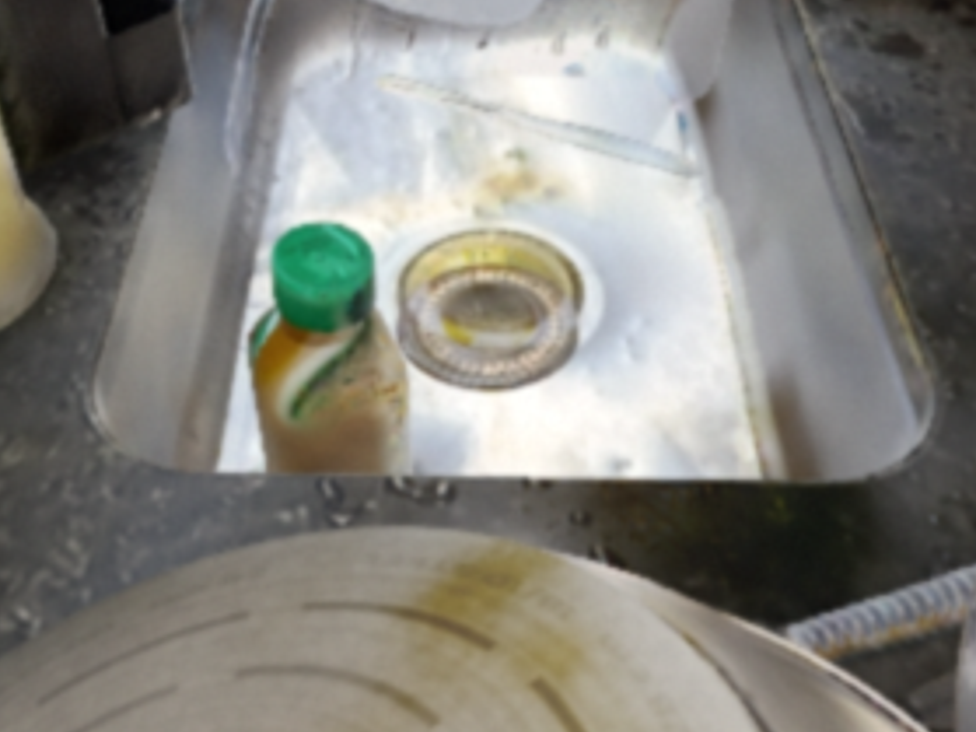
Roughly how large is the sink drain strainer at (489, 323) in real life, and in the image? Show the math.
Real size ≈ 8.8 cm
Endpoints: (402, 323), (576, 323)
Apparent size = 576 - 402 = 174 px
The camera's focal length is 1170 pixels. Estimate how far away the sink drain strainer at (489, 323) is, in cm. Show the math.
Distance = focal length * real size / apparent size = 1170 * 8.8 / 174 = 59.2 cm
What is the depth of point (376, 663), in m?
0.21
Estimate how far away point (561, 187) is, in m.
0.67
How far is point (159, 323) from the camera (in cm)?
49.9
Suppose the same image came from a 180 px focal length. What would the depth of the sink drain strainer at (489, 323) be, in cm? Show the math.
Distance = focal length * real size / apparent size = 180 * 8.8 / 174 = 9.1 cm
